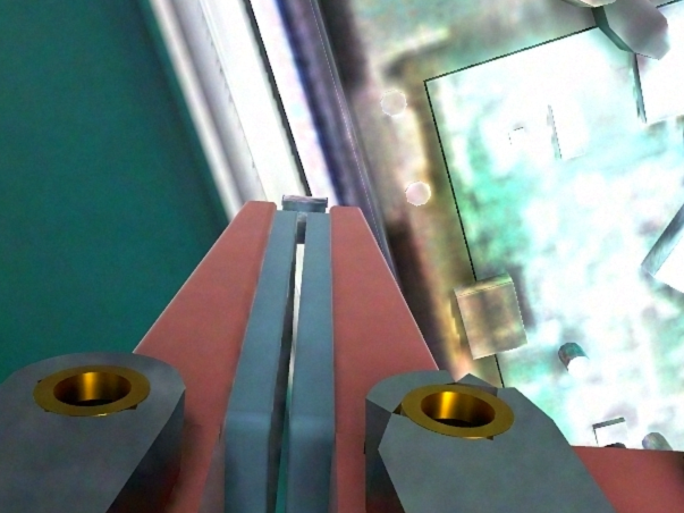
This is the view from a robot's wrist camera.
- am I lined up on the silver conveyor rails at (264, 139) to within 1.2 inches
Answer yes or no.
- yes
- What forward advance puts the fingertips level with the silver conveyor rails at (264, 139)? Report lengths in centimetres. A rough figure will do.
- roughly 5 centimetres
